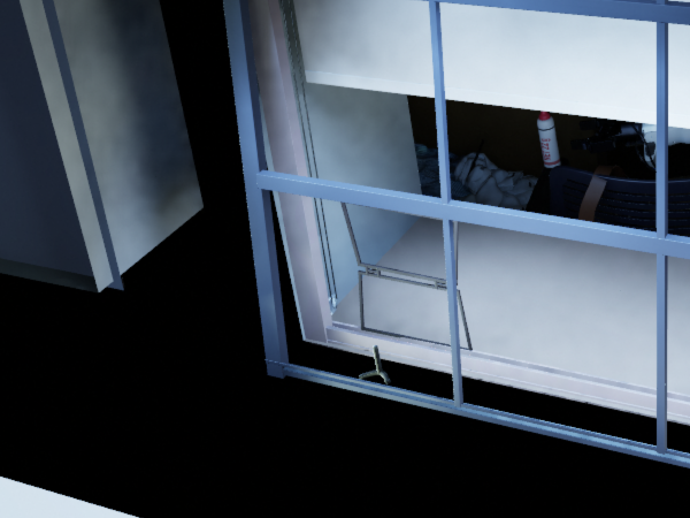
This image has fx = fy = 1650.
farther from viewpoint the spot at (629, 330) vs the spot at (240, 443)	The spot at (240, 443).
camera-to-white bottle at (549, 149) distance	384 cm.
camera-nearest of the spot at (277, 304) and the spot at (224, 185)	The spot at (277, 304).
depth offset the spot at (245, 410) relative to the spot at (634, 101)	138 cm.
the white bottle at (549, 149) to the spot at (629, 330) straight line	77 cm.
estimated 3D distance, the spot at (245, 410) to the spot at (634, 101)	169 cm.
the spot at (599, 92) depth estimate	279 cm.
